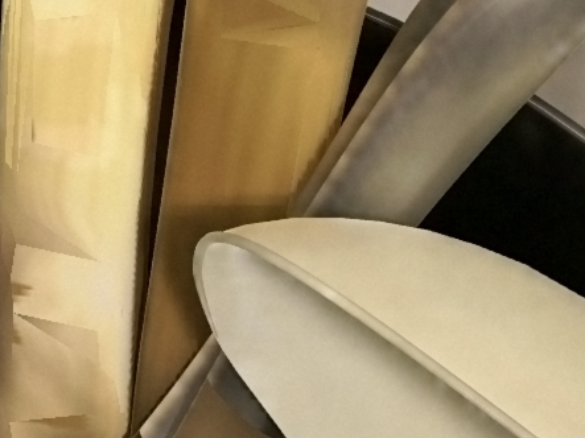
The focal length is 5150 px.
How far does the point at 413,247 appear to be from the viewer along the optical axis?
1.872 ft

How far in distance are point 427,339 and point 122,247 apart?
0.09 metres

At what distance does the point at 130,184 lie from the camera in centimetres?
62.8

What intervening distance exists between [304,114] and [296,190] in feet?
0.04

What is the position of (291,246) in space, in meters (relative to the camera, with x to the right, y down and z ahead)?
(0.000, 0.003, 0.568)

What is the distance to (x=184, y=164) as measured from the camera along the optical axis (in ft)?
2.04

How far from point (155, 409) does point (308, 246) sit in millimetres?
77

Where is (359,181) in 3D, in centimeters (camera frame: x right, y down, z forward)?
(0.8, -0.4, 59.8)

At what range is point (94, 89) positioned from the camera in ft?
2.05

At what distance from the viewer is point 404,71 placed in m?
0.59

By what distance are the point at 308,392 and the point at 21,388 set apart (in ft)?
0.17

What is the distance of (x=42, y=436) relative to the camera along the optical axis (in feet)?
2.13

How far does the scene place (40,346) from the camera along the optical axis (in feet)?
2.10

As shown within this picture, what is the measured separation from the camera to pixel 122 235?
0.63 meters

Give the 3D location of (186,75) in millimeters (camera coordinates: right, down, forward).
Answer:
(-13, -17, 615)

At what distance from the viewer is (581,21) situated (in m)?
0.58
